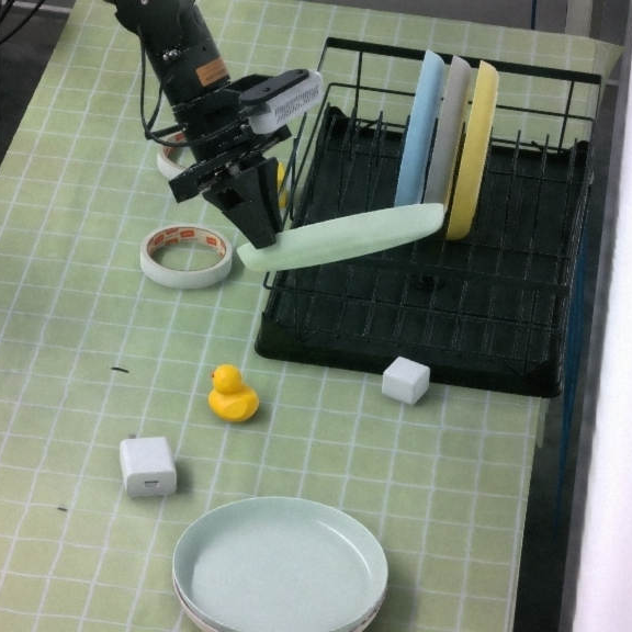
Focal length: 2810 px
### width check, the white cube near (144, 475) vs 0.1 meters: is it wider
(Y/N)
N

